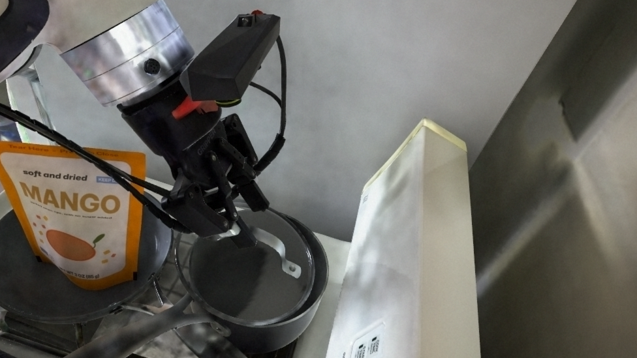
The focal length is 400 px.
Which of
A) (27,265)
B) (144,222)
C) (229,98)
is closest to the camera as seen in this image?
(229,98)

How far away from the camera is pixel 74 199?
1.366 feet

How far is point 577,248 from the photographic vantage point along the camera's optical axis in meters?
0.47

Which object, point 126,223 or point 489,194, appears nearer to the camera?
point 126,223

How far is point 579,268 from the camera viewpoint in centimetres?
45.3

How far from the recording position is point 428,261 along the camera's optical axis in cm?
32.7

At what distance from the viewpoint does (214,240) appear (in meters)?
0.45

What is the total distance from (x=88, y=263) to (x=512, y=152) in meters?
0.68

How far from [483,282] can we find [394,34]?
1.450 feet

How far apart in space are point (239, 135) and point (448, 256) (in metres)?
0.24

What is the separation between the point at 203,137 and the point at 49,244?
251 millimetres

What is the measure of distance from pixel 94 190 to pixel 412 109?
381mm

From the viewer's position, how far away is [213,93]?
267 millimetres

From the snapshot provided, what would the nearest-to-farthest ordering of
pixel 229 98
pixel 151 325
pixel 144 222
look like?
pixel 229 98, pixel 151 325, pixel 144 222

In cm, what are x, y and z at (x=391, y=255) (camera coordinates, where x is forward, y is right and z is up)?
(37.5, 6.8, -7.2)

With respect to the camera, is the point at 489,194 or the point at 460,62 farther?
the point at 489,194

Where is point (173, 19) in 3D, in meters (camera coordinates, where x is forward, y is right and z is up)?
(0.311, -0.113, 0.123)

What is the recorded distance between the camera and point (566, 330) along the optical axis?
1.454ft

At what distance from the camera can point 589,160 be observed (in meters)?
0.49

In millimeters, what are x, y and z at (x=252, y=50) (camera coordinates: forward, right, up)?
(293, -48, 94)

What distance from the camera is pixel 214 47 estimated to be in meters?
0.29

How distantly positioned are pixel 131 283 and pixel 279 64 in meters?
0.34
